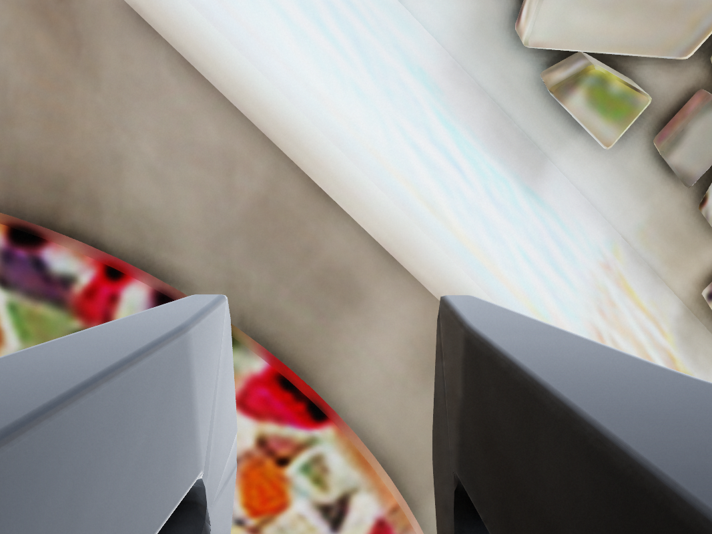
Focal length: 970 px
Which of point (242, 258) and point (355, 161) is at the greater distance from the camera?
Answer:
point (242, 258)
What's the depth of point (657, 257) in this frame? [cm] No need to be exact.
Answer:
15
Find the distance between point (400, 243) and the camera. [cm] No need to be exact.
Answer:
12
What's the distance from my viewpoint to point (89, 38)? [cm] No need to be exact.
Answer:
13
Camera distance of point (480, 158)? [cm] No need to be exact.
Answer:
13
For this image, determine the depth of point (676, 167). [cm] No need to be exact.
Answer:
13
